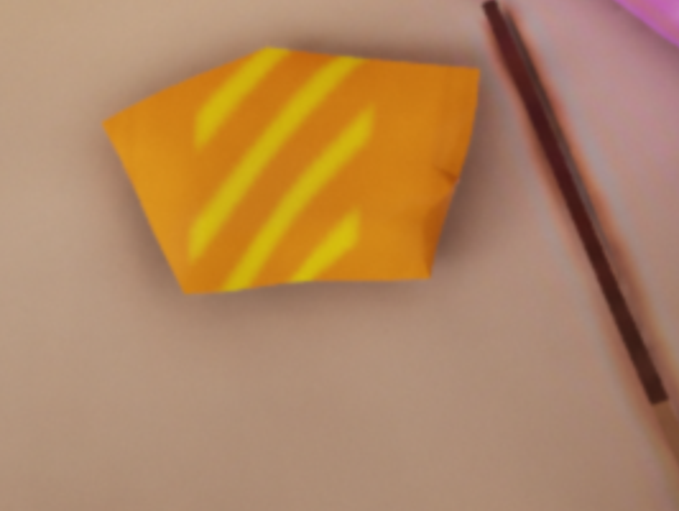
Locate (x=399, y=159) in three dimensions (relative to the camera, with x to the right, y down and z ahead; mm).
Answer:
(8, -13, 132)

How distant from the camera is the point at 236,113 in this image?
0.420ft

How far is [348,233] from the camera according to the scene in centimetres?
13.1

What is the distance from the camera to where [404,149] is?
0.132 meters

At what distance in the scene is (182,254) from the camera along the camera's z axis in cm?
12.6

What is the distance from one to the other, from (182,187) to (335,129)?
0.90 inches

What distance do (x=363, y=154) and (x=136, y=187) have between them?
1.25 inches

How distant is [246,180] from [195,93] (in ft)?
0.047

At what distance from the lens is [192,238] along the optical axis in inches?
4.96

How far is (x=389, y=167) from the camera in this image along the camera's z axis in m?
0.132

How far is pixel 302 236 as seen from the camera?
0.130 m

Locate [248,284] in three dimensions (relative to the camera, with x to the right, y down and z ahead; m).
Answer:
(-0.013, 0.004, 0.130)

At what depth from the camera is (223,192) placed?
127 millimetres
